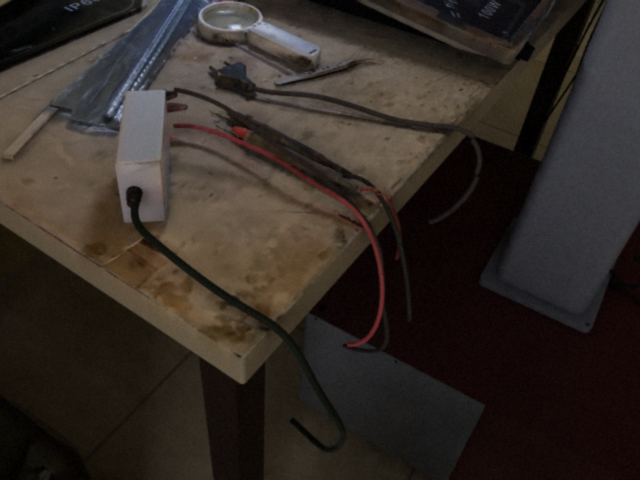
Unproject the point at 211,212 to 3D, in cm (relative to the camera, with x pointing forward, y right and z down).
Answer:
(49.1, -8.6, -2.2)

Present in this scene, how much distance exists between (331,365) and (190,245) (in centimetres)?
56.0

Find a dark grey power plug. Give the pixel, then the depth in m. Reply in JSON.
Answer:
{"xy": [239, 77], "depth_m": 0.610}

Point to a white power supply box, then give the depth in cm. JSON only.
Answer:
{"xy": [138, 120], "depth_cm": 47.1}

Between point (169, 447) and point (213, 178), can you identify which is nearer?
point (213, 178)

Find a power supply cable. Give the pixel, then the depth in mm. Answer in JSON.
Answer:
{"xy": [146, 234], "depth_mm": 425}

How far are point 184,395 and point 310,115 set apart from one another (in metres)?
0.733

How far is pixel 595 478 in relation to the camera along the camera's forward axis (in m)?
0.804

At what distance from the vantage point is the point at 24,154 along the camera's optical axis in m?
0.525

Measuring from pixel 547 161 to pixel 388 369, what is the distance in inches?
14.26

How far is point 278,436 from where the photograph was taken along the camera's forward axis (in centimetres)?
110.9

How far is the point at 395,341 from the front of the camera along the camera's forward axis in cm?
89.8

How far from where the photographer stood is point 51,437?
25.32 inches

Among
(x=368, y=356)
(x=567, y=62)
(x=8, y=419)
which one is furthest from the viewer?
(x=567, y=62)

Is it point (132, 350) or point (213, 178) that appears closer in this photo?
point (213, 178)

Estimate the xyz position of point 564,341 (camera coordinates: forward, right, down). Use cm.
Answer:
(92.0, 36.0, 15.0)

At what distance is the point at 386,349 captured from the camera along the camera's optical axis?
88.7cm

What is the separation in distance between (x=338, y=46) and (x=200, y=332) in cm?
40.9

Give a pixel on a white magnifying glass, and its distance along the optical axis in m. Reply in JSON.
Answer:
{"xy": [226, 29], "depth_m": 0.673}

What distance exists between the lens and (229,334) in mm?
410

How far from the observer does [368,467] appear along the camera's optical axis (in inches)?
42.56
